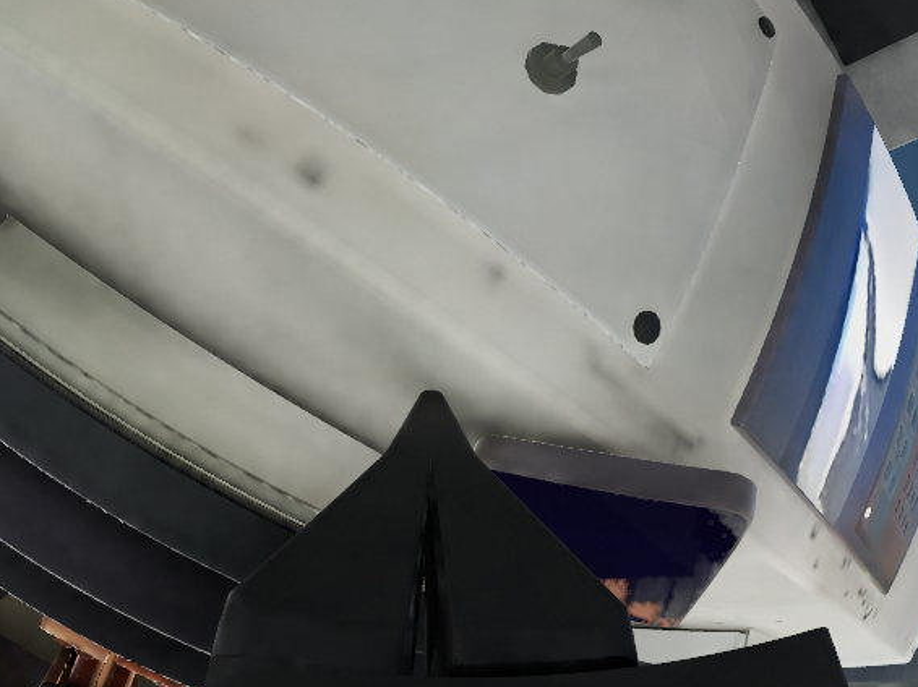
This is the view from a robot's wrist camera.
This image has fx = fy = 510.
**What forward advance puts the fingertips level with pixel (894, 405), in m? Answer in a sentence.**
The along-axis distance from the fingertips to pixel (894, 405) works out to 0.030m.

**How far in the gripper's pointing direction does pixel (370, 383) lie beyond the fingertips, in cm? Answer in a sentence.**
The forward offset of pixel (370, 383) from the gripper's fingertips along the gripper's axis is 0.6cm.

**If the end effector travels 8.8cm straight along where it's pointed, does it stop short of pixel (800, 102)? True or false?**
False.

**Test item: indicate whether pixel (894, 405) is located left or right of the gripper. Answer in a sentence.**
Aligning the TCP with pixel (894, 405) requires a shift to the right.

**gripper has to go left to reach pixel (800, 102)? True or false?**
False.

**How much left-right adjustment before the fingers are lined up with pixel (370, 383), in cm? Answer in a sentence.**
Centering the tool tip on pixel (370, 383) calls for a sideways translation of 1.5cm left.

